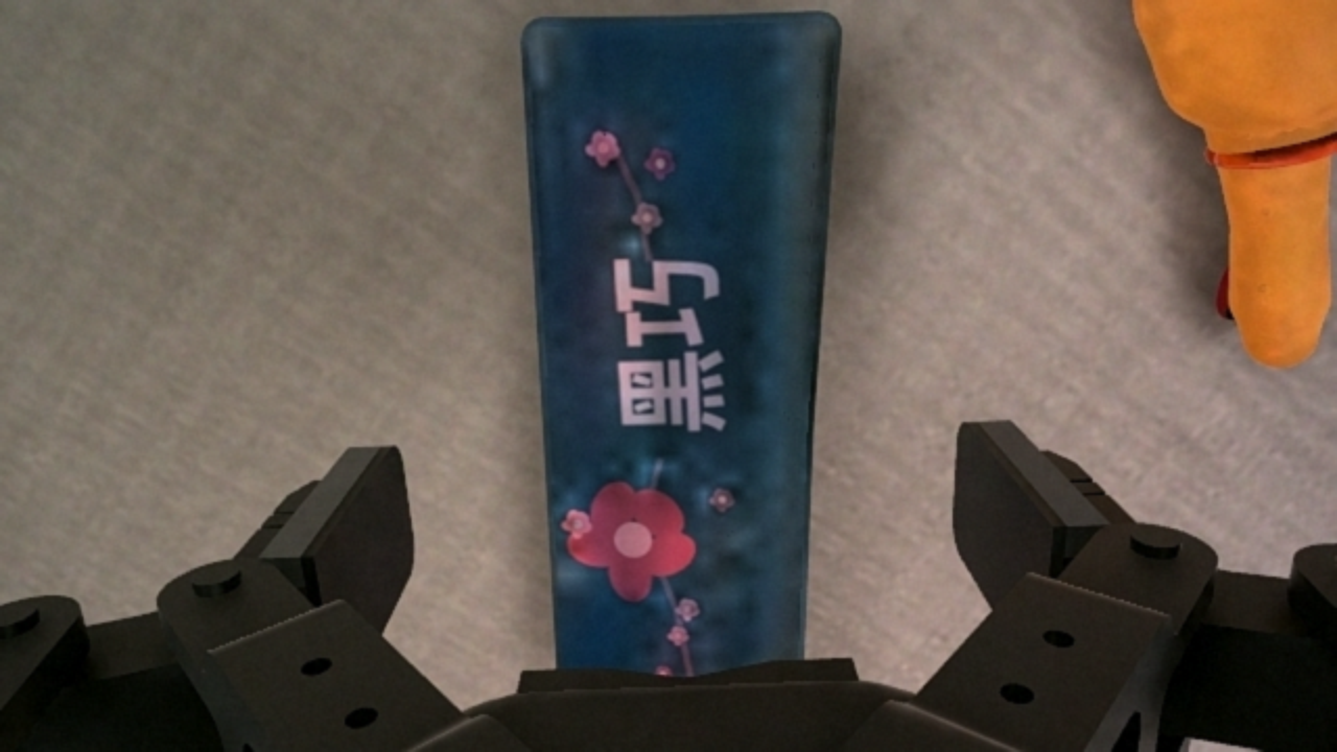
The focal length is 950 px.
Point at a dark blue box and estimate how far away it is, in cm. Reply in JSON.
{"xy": [707, 402], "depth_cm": 18.6}
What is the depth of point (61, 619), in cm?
9.8
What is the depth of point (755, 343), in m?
0.182
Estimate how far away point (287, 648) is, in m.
0.082
